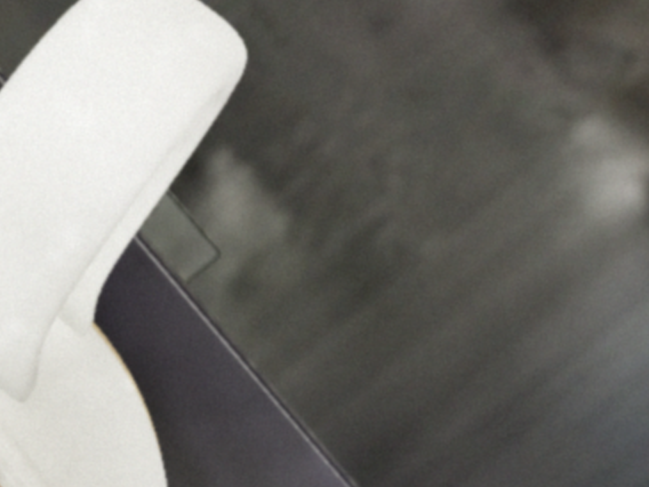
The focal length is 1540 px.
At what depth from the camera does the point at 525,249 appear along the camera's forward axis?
1.055 m

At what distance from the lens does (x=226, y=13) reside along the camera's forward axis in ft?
3.363

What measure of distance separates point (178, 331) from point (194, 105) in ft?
0.469

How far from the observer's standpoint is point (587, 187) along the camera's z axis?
105.7 cm

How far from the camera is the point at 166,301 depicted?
0.933 ft

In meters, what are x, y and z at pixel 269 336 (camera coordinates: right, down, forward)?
(-0.038, 0.063, 1.042)

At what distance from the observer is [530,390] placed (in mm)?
1062

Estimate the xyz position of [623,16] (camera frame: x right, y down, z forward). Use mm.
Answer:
(197, -151, 1051)

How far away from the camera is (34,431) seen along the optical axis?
5.48 inches

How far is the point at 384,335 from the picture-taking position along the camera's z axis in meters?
1.050

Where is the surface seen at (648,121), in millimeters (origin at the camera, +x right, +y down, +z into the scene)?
(214, -82, 1058)

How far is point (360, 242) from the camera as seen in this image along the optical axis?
1044 millimetres

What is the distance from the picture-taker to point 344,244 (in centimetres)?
104.3
